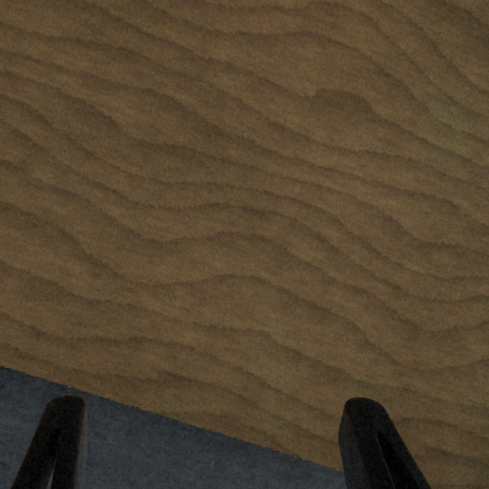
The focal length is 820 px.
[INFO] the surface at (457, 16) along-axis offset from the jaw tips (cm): 8.5
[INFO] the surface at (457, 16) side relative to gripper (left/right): right
